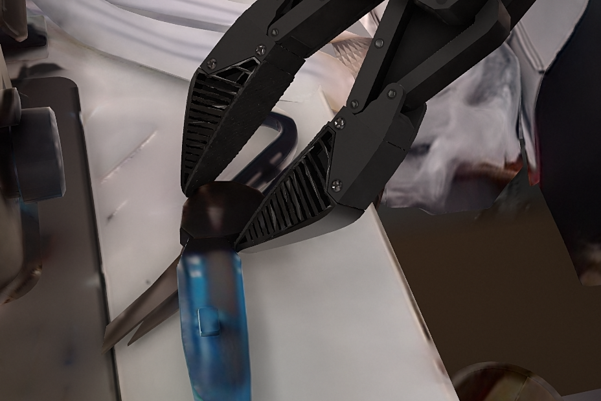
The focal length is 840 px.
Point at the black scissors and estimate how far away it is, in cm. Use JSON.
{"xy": [146, 306], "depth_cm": 36.7}
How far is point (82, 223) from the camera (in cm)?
40.3
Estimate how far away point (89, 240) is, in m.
0.397
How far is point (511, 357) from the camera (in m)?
1.162
